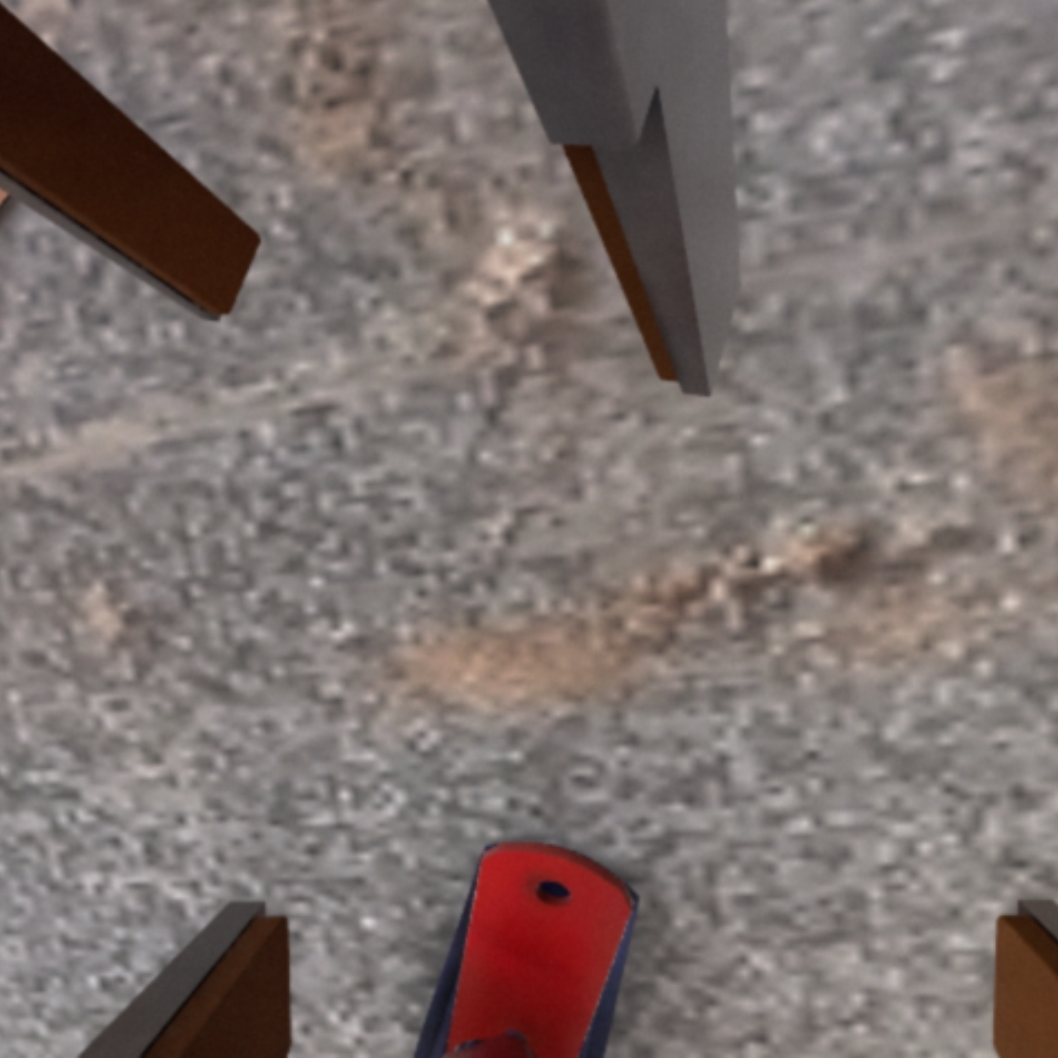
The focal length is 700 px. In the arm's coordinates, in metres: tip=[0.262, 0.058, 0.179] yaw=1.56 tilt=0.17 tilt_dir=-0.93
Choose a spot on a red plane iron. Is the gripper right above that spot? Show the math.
Red plane iron: pixel (533, 949)
Spot straight below the gripper: (674, 667)
Offset right in the image ≈ -0.027 m
Offset up in the image ≈ -0.052 m
Image right, in the arm's axes = (cos(yaw), sin(yaw)) = (cos(1.56), sin(1.56)) = (0.011, 1.000)
Image up, in the arm's axes = (-sin(yaw), cos(yaw)) = (-1.000, 0.011)
Move = offset right × image right + offset up × image up = -0.027 × (0.011, 1.000) + (-0.052) × (-1.000, 0.011) = (0.052, -0.028) m
New position = tip + move = (0.262, 0.058) + (0.052, -0.028) = (0.314, 0.030) m
Distance to move = √(0.052² + (-0.028)²) = 0.059 m
Lined up (within 0.02 m)? 0.059 ≥ 0.02, so no
